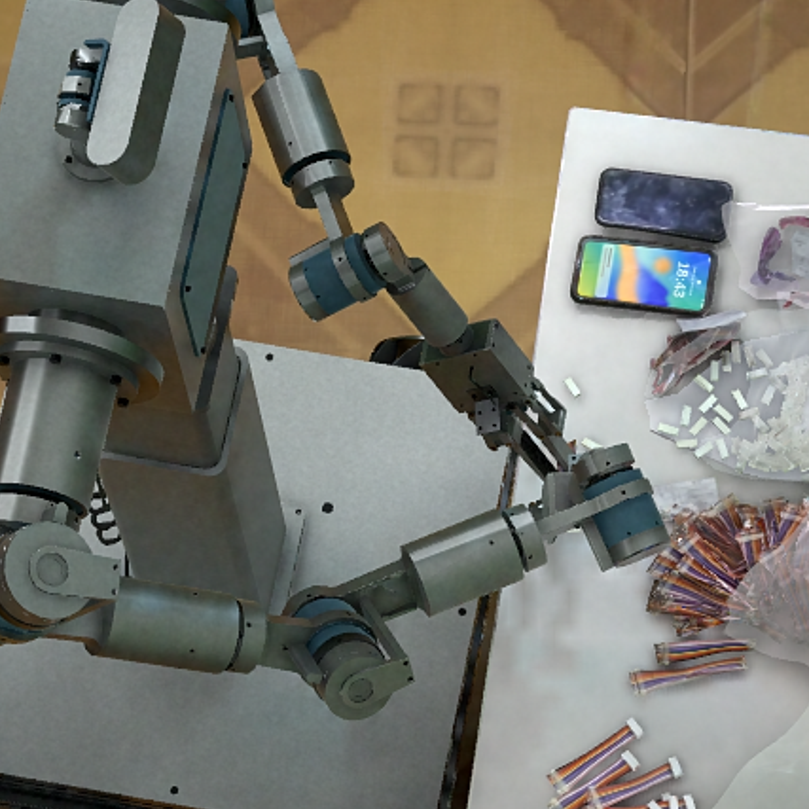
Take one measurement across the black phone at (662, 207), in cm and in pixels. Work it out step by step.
Real span ≈ 6.7 cm
Edge pixels: (658, 234), (668, 174)
Span in pixels = √((668 - 658)² + (234 - 174)²) = 61 px
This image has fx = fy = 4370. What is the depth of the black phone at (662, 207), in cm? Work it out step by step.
Distance = focal length · real span / span in pixels = 4370 · 6.7 / 61 = 480.0 cm
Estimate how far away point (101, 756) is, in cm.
487.1
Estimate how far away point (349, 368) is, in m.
5.02
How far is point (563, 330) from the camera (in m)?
4.55
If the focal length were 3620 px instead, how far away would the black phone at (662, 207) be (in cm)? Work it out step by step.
Distance = focal length · real span / span in pixels = 3620 · 6.7 / 61 = 397.6 cm
